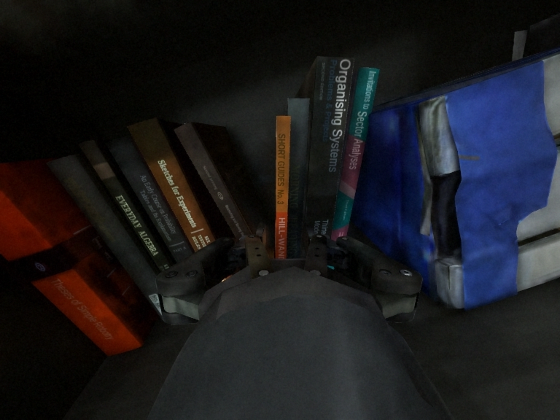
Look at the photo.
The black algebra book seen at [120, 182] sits 21 centimetres from the camera.
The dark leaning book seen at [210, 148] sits 23 centimetres from the camera.
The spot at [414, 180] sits 16 centimetres from the camera.
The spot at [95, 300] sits 21 centimetres from the camera.
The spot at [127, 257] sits 23 centimetres from the camera.
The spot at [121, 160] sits 20 centimetres from the camera.
